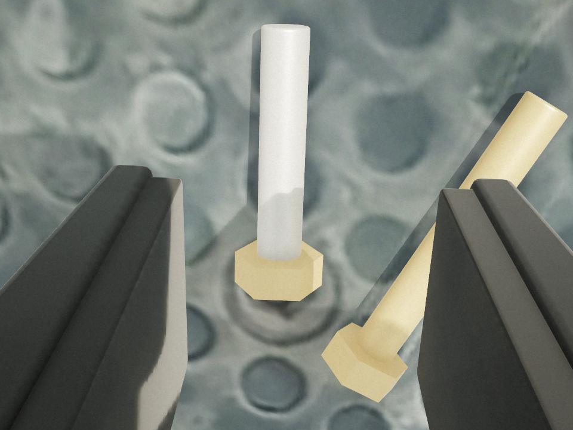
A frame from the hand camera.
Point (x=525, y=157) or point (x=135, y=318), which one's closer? Point (x=135, y=318)
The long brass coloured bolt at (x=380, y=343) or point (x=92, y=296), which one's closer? Point (x=92, y=296)
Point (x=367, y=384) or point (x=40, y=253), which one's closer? Point (x=40, y=253)
